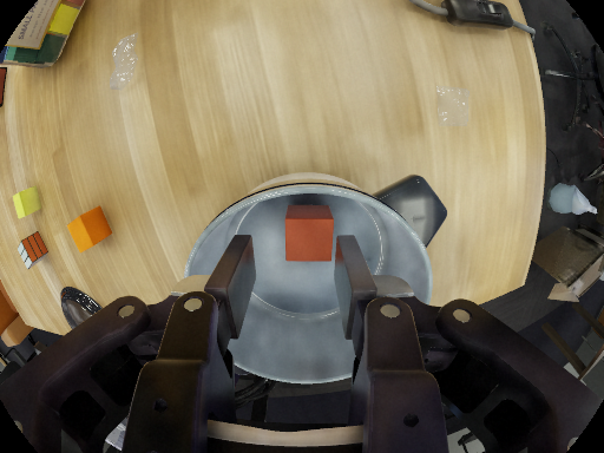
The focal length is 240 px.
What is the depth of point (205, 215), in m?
0.153
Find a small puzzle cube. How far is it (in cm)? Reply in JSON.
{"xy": [32, 254], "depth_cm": 14.4}
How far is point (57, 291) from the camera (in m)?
0.192
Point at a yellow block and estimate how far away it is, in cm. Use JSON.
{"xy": [32, 199], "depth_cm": 13.4}
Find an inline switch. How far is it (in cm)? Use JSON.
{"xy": [460, 8], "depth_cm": 8.3}
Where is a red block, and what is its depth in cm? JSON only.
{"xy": [315, 225], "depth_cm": 12.5}
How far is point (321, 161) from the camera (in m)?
0.141
